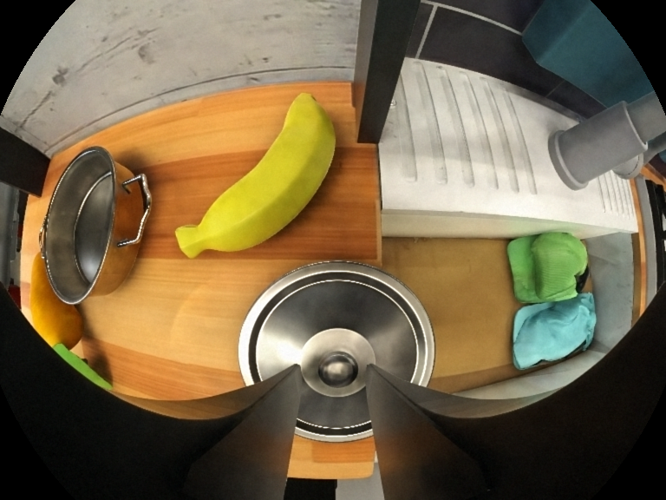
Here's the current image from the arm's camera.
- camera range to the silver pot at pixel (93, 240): 11.8 cm
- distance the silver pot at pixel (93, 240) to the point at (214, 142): 11.7 cm
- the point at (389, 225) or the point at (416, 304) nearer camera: The point at (416, 304)
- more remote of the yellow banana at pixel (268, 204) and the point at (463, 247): The point at (463, 247)
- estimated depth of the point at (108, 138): 12.8 cm
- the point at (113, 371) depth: 11.1 cm
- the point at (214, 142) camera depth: 12.5 cm
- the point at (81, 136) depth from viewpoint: 12.4 cm
